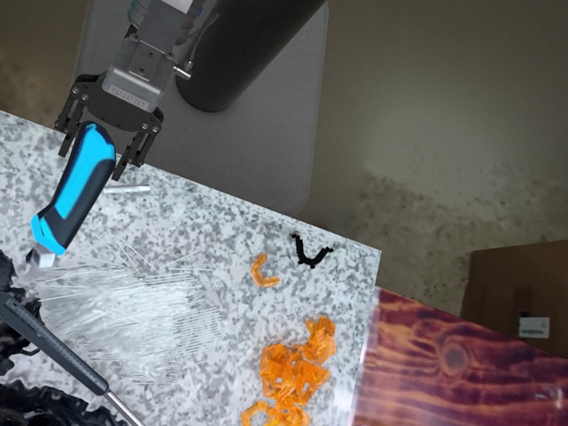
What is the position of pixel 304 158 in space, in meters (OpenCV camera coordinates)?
(0.041, -0.107, 1.423)

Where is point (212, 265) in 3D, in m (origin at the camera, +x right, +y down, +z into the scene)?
(-0.080, 0.059, 0.807)

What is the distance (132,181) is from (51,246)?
0.14 m

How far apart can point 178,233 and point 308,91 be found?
732 mm

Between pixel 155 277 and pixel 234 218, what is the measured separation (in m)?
0.12

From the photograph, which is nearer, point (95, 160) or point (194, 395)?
point (95, 160)

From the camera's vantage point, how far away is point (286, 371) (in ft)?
2.63

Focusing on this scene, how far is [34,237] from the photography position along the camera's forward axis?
26.88 inches

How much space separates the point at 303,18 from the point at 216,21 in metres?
0.17

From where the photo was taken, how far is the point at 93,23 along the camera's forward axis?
131.8 centimetres

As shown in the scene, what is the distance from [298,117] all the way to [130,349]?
79.4 cm

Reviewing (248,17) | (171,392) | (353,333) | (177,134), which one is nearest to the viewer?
(171,392)

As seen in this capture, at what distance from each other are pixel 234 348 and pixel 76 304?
0.590 feet

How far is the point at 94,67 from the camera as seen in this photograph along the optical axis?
1.30m

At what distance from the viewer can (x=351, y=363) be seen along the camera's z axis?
849mm

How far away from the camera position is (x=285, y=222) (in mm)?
851

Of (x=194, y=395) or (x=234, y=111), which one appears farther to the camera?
(x=234, y=111)

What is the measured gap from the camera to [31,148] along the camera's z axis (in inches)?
29.77

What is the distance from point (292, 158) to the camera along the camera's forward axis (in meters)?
1.41

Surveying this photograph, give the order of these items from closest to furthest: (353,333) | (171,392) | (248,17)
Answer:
(171,392) < (353,333) < (248,17)

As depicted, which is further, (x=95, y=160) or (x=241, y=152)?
(x=241, y=152)

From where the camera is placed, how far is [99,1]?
4.366 ft

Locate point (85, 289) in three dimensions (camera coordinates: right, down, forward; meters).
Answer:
(-0.204, 0.078, 0.740)
